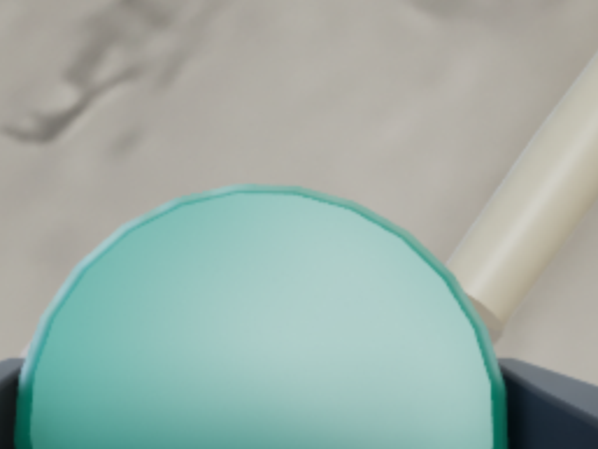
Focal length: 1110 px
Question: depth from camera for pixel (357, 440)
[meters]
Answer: ~0.075 m

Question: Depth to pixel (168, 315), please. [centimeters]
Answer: ~7.8 cm

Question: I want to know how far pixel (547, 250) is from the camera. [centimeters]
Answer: ~31.6 cm

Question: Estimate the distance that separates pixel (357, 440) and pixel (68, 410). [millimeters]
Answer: ~20 mm

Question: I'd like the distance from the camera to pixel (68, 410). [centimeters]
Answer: ~7.5 cm

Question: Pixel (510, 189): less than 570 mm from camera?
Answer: Yes

